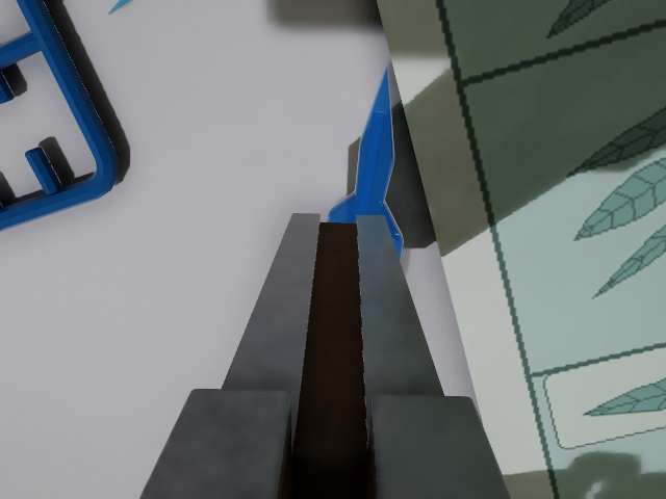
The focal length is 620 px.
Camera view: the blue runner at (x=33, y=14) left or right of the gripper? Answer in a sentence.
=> The blue runner at (x=33, y=14) lies to the gripper's left.
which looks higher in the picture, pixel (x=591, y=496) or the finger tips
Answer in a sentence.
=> The finger tips are higher in the picture.
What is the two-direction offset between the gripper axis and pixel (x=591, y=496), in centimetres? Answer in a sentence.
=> To center pixel (x=591, y=496) on the tool axis, the gripper moves 4.5 centimetres to the right and 4.7 centimetres down.
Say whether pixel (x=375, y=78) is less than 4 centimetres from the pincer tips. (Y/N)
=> Y.
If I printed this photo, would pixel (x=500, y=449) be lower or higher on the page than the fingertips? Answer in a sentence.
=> Pixel (x=500, y=449) is lower in the photo.
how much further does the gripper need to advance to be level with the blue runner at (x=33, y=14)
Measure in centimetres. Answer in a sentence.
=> The along-axis distance from the fingertips to the blue runner at (x=33, y=14) works out to 1.0 centimetres.
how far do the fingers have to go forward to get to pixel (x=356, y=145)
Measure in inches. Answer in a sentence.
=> In the gripper's forward direction, the gap from the tips to pixel (x=356, y=145) measures 0.6 inches.
